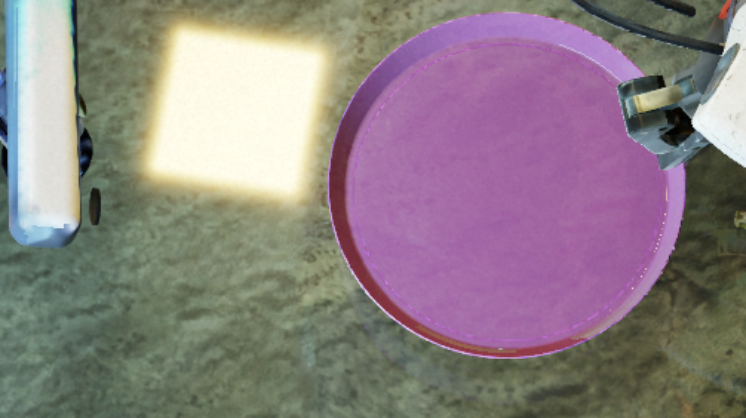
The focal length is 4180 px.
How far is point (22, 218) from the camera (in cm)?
198.5
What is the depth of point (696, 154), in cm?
216.6
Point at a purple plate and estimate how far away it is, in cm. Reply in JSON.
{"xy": [513, 186], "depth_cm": 218.9}
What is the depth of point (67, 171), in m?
1.998
